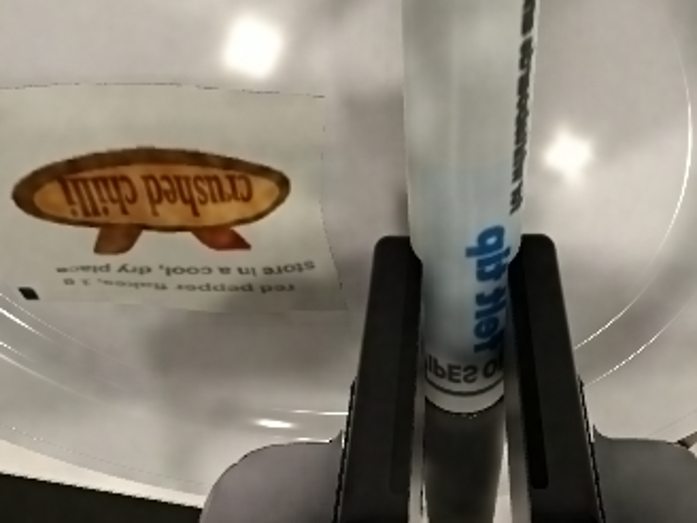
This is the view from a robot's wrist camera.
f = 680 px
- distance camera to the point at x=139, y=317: 5.7 inches.
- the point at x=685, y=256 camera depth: 4.3 inches.
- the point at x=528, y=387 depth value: 2.7 inches.
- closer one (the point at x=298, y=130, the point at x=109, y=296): The point at x=298, y=130.
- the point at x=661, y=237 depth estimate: 4.3 inches.
